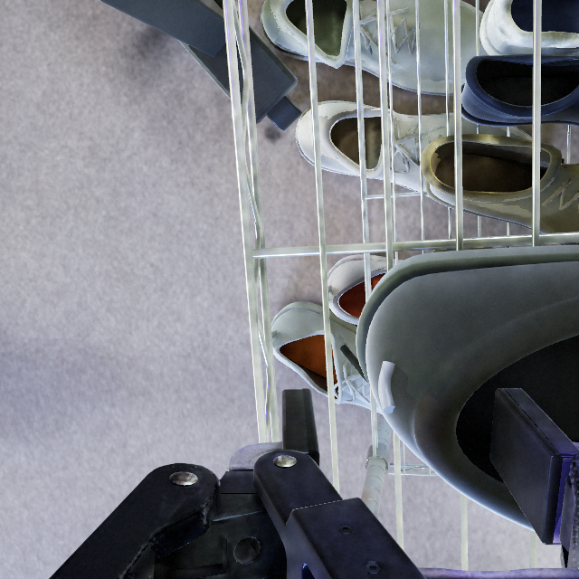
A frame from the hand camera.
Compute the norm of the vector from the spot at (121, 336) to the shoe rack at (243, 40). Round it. 76 centimetres
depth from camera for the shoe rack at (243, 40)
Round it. 28 centimetres
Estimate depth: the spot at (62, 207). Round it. 95 centimetres
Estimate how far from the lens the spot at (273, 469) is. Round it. 12 centimetres
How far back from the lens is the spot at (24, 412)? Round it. 105 centimetres
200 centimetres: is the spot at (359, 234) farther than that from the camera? No
